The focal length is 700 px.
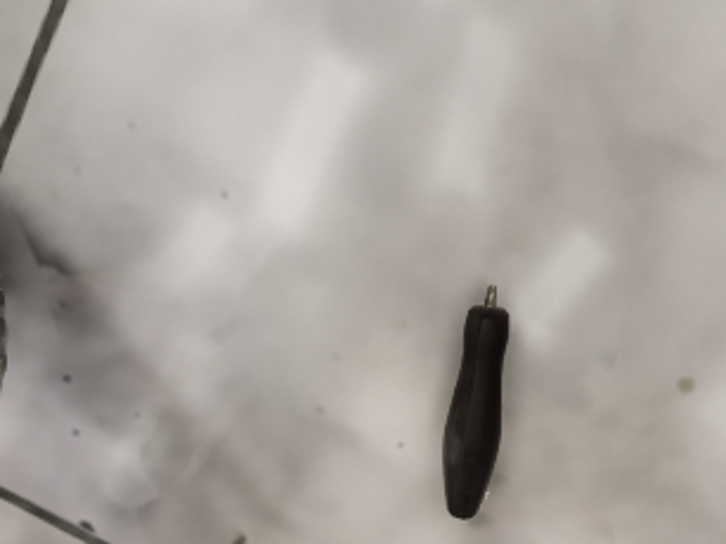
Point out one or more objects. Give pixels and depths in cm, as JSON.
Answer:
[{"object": "black handled screwdriver", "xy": [459, 471], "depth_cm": 26.4}]

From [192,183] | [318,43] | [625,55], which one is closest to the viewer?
[625,55]

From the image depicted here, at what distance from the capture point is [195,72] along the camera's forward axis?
277 millimetres

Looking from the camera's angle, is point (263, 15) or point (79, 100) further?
point (79, 100)

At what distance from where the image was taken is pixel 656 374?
26.1 cm

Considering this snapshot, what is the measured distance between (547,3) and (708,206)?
92 mm

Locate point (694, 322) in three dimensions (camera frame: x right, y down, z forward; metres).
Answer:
(0.129, 0.019, 0.253)

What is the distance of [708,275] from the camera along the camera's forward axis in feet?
0.816

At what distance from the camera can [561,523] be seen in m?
0.283

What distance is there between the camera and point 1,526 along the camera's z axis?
1.120ft

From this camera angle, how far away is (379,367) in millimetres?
286

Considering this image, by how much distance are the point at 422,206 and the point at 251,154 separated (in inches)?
2.57

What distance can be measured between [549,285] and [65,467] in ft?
0.733

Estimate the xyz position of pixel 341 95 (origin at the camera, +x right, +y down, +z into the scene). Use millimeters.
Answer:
(-5, -62, 267)

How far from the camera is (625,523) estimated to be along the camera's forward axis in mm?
277

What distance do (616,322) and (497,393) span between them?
2.14 inches

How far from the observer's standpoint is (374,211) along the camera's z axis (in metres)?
0.273

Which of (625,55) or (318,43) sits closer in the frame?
(625,55)
